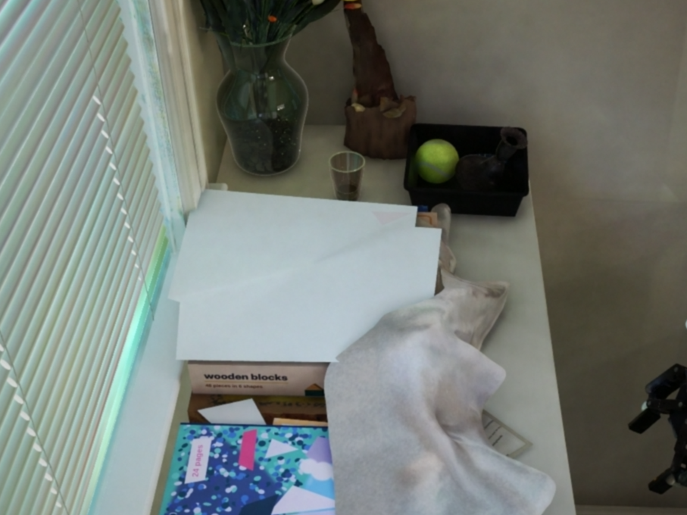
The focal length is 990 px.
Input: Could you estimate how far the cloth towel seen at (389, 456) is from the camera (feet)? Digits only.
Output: 3.2
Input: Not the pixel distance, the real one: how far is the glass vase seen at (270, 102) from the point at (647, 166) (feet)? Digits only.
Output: 2.1
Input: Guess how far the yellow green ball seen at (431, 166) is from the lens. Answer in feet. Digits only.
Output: 4.6
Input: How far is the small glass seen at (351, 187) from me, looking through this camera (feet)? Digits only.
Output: 4.6
